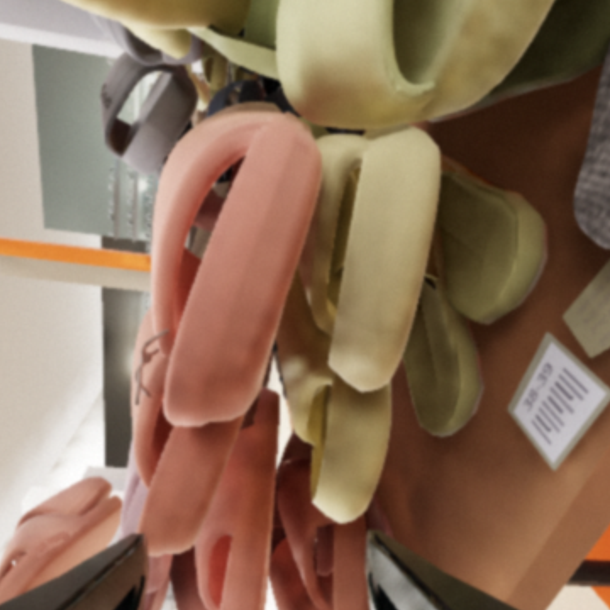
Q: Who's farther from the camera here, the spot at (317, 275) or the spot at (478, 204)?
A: spot at (478, 204)
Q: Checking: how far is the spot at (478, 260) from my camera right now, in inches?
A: 9.3
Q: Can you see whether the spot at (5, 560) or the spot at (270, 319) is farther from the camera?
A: spot at (5, 560)
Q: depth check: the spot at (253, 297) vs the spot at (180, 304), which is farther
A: spot at (180, 304)
